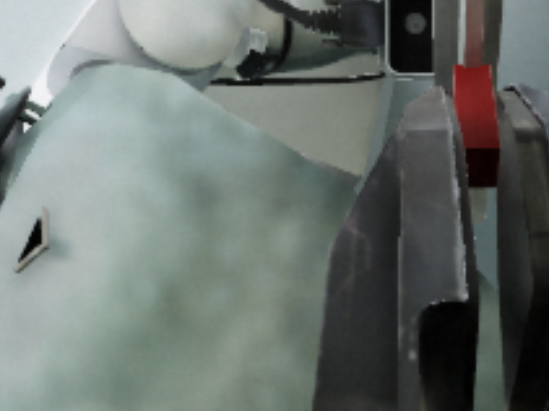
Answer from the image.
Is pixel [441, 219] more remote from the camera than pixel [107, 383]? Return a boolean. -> false
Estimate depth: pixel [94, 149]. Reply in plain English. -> Along the camera's viewing axis, pixel [94, 149] is 24.2cm out.
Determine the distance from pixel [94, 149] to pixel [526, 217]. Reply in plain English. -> The segment joining pixel [94, 149] and pixel [526, 217] has a length of 20.7cm.
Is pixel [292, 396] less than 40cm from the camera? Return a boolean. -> true
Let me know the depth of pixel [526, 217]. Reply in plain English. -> The camera is separated from pixel [526, 217] by 5.9cm.
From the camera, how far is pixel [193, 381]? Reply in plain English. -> Seen from the camera, pixel [193, 381] lies at a depth of 21.6cm.
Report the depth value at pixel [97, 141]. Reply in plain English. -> Along the camera's viewing axis, pixel [97, 141] is 24.4cm out.
